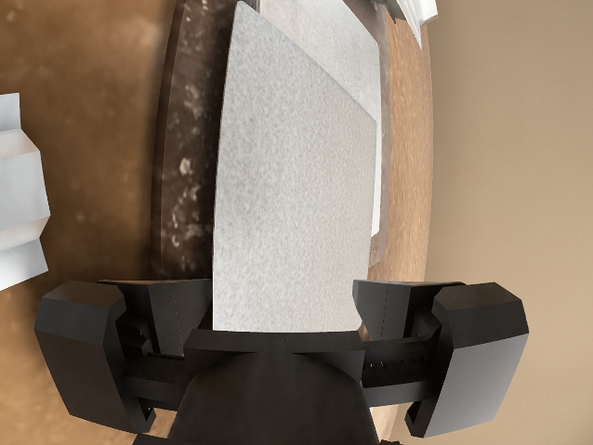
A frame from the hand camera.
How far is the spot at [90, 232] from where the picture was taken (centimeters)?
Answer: 12.2 cm.
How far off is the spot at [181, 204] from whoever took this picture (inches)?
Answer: 6.3 in.
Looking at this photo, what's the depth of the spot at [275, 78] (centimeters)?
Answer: 19.4 cm.
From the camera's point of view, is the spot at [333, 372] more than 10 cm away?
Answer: No.
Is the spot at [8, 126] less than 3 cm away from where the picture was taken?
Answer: No.
